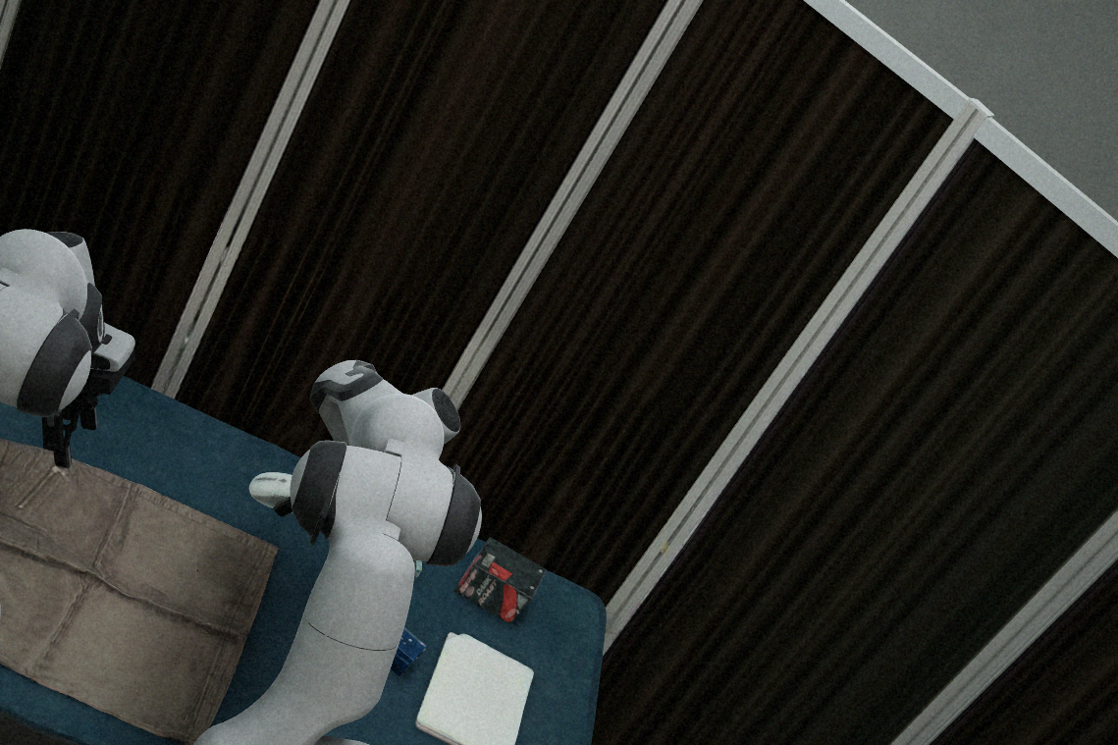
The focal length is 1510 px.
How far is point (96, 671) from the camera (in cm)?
210.9
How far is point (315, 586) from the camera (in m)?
1.64
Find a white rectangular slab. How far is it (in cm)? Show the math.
Pixel: (471, 697)
Opposite edges: (429, 681), (522, 716)
Size in pixels = sqrt((522 - 429)^2 + (716 - 681)^2) = 99 px
Physical size: about 16.0 cm
Depth = focal length * physical size / size in pixels = 1510 * 16.0 / 99 = 244.0 cm
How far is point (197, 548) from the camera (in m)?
2.35
